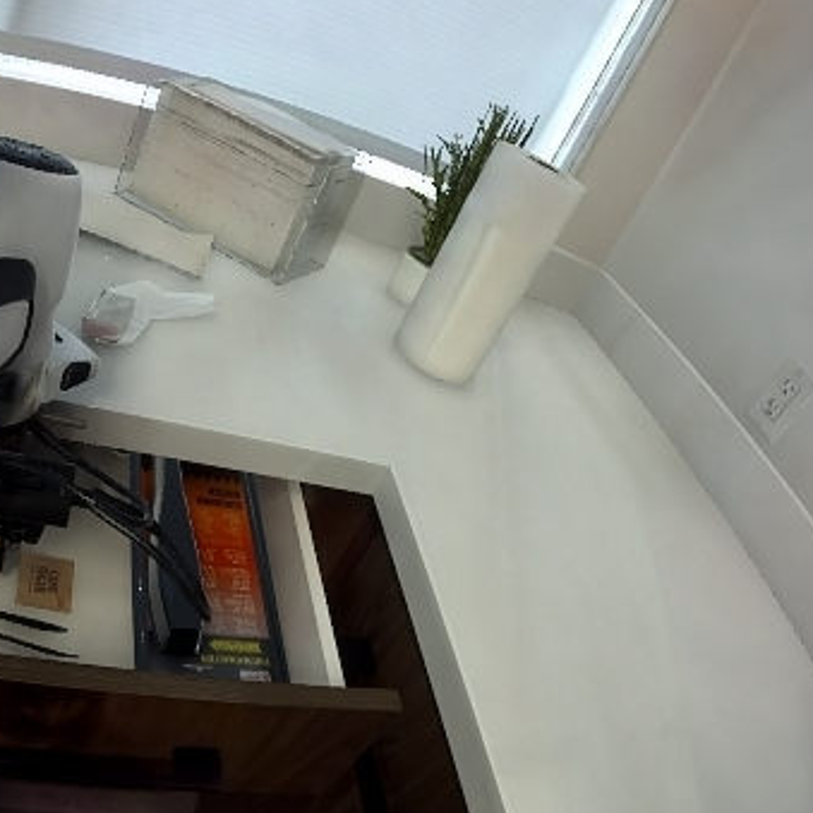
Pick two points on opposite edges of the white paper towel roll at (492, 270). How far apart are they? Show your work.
True size: about 10.7 cm
Edges: (443, 241), (525, 290)
Size in the image = sqrt((525 - 443)^2 + (290 - 241)^2) = 96 px
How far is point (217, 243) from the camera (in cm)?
89.6
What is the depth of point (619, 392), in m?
1.103
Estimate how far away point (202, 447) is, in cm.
63.2
